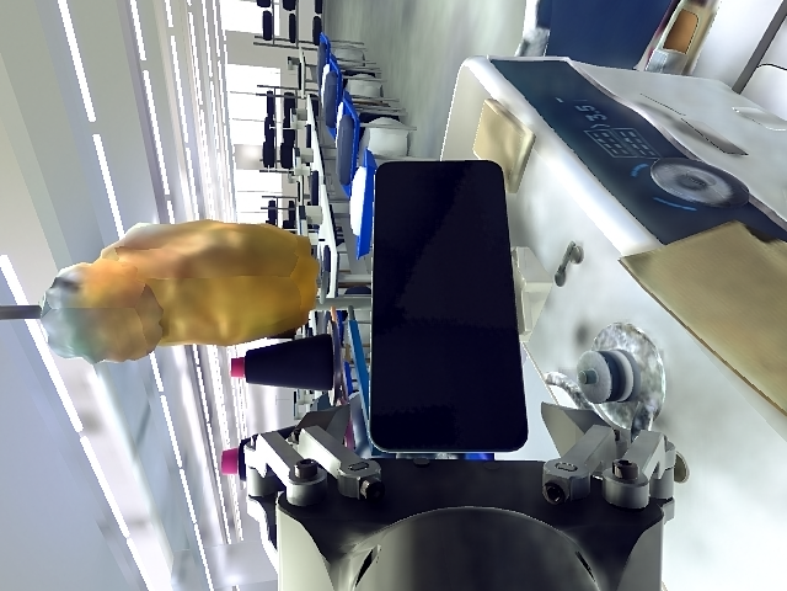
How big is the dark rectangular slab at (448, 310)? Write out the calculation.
True span ≈ 16.0 cm
Opposite edges: (448, 160), (448, 453)
Span in the image = 453 - 160 = 293 px
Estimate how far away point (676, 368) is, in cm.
17.0
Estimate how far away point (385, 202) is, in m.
0.27
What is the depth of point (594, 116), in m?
0.28
